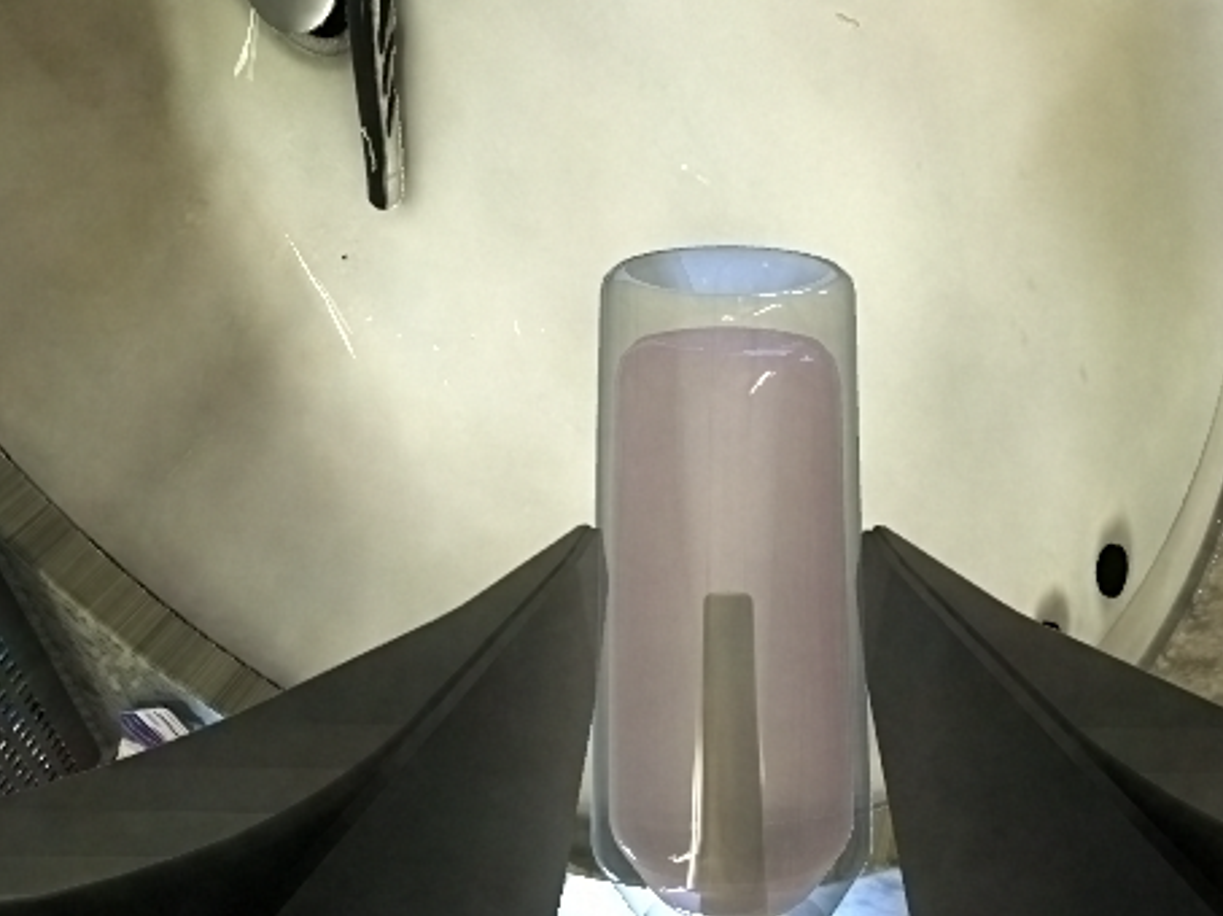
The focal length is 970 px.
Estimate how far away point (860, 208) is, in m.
0.275
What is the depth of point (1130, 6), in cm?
16.9
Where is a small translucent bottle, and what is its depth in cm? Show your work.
Pixel: (720, 343)
Edges: (598, 603), (864, 603)
Apparent size = 864 − 598 = 266 px
Real size ≈ 3.0 cm
Distance from the camera = focal length × real size ÷ apparent size = 970 × 3.0 ÷ 266 = 10.9 cm
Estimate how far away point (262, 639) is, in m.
0.376
